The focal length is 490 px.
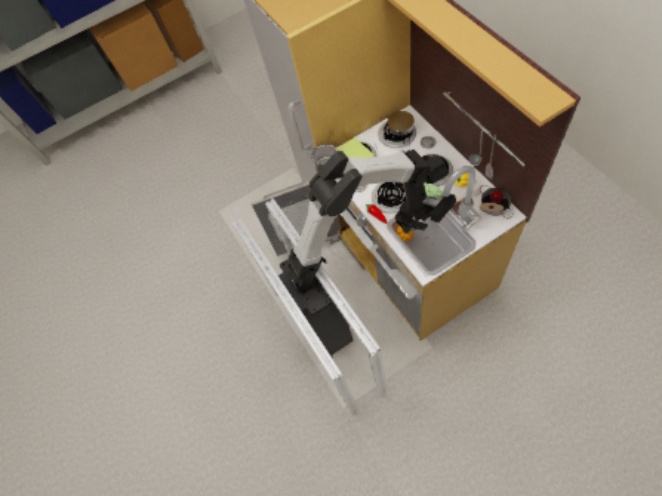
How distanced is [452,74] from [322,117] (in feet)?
1.329

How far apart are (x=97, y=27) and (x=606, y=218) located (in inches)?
95.26

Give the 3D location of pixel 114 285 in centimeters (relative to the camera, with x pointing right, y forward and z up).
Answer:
(-93.6, 212.7, -16.2)

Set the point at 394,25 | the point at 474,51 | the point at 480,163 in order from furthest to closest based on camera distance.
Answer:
1. the point at 480,163
2. the point at 394,25
3. the point at 474,51

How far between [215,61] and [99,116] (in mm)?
652

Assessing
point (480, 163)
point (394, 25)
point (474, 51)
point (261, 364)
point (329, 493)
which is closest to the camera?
point (474, 51)

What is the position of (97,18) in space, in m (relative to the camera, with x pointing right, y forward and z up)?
(-1.017, 2.175, 0.998)

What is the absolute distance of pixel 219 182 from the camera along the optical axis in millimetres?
2319

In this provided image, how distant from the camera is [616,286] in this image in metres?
1.809

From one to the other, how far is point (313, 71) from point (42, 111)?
1.725 meters

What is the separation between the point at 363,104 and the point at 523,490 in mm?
1350

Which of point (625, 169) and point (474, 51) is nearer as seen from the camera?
point (474, 51)

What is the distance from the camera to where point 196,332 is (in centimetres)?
196.4

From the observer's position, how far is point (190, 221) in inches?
87.99

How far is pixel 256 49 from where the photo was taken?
2738mm

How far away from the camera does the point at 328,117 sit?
1537 mm

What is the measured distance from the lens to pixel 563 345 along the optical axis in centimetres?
173.2

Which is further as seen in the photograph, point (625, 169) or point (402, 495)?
point (625, 169)

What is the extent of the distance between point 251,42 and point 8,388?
6.824ft

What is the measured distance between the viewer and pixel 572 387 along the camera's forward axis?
65.35 inches

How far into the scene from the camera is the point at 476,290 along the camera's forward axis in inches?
67.67

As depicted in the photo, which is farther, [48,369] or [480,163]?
[48,369]

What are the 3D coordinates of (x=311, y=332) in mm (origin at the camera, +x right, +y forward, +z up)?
(-52, 1329, -232)
